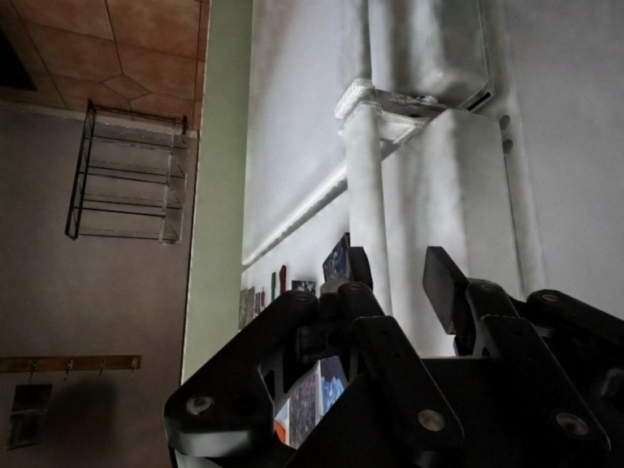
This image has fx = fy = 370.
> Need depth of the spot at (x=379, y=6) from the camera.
11.2 in.
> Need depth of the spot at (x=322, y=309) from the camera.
4.8 in.
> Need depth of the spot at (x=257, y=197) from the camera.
29.9 in.
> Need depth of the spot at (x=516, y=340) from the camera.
3.6 in.
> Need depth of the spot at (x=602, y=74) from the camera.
10.6 in.
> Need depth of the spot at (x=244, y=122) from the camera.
43.4 in.
